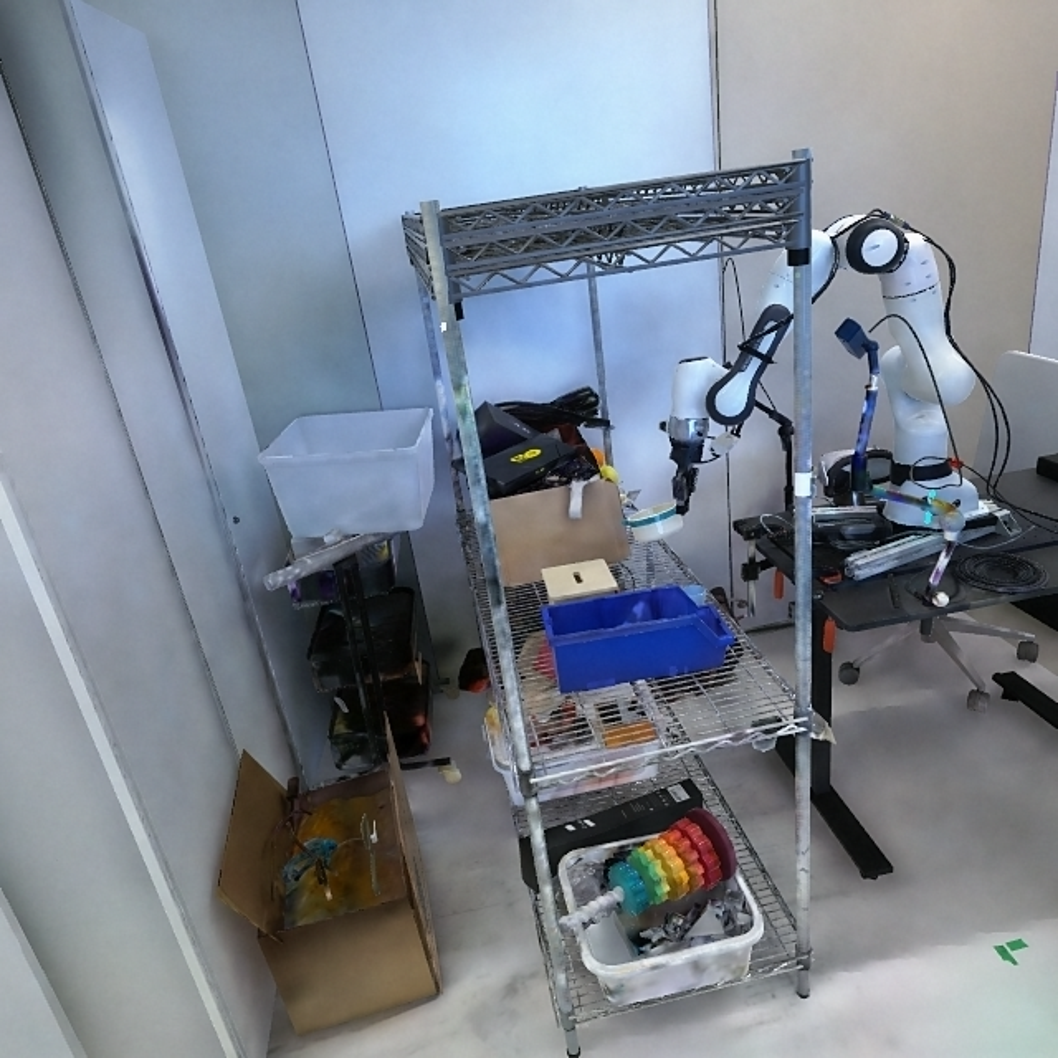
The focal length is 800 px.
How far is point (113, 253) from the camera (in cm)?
169.2
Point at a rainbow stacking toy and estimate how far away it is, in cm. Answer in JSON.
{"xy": [673, 867], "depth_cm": 158.8}
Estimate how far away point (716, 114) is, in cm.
235.7
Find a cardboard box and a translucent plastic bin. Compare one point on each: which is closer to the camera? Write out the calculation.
Cardboard box: at (301, 936), depth ≈ 164.9 cm
Translucent plastic bin: at (319, 473), depth ≈ 211.7 cm
Comparison: 164.9 < 211.7
Closer: cardboard box
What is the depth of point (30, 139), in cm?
139.1
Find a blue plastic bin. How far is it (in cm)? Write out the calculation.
Pixel: (657, 629)
Edge pixels: (631, 592), (646, 679)
Apparent span = √((646 − 631)² + (679 − 592)²) = 88 px
True span ≈ 17.8 cm
Distance = focal length × true span ÷ apparent span = 800 × 17.8 ÷ 88 = 161.8 cm
